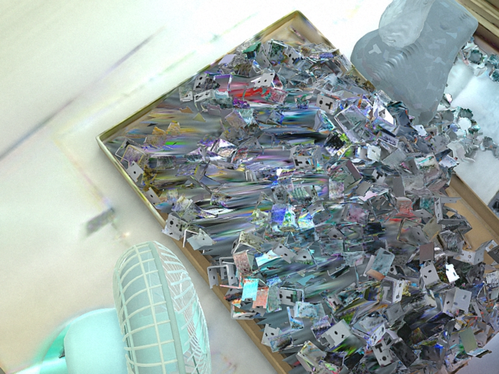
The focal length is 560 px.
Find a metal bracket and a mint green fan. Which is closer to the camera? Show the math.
Metal bracket: pixel (263, 292), depth ≈ 79.1 cm
Mint green fan: pixel (149, 342), depth ≈ 54.1 cm
Compare the depths: 54.1 < 79.1
Closer: mint green fan
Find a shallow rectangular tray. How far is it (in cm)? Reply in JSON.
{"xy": [102, 138], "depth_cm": 92.0}
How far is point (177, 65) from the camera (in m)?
1.01
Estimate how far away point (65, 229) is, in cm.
89.4
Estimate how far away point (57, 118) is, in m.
0.96
